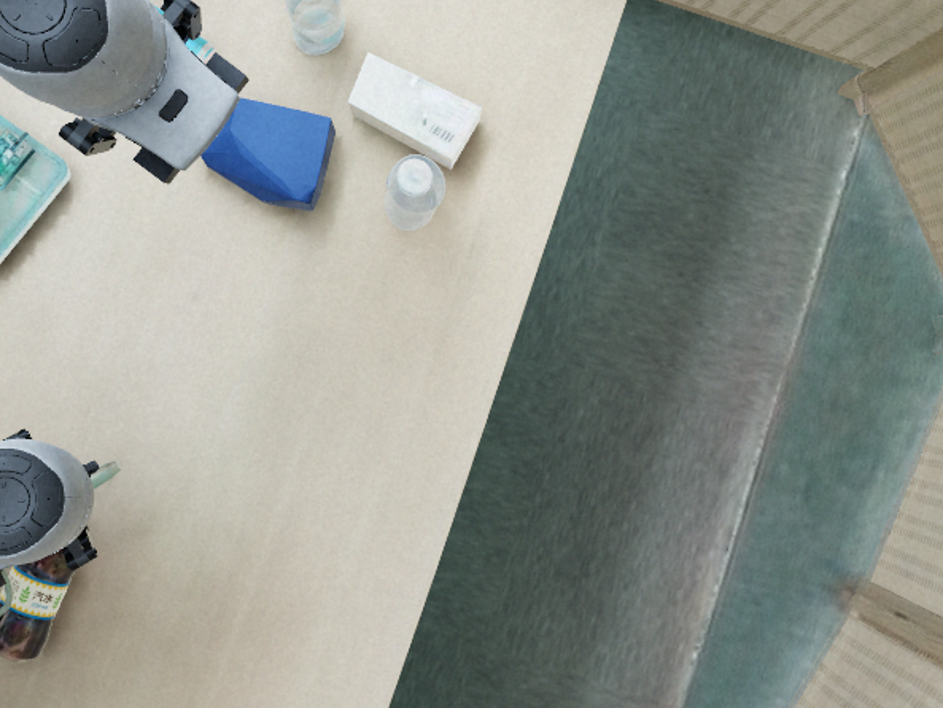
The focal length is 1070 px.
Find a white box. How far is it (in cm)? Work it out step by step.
Pixel: (385, 83)
Edge pixels: (354, 82), (468, 139)
Apparent span = √((468 − 354)² + (139 − 82)²) = 127 px
Physical span ≈ 13.3 cm
Distance = focal length × physical span ÷ apparent span = 1070 × 13.3 ÷ 127 = 112.1 cm
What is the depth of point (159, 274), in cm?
114.7
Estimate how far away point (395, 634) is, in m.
1.122
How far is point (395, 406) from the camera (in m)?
1.143
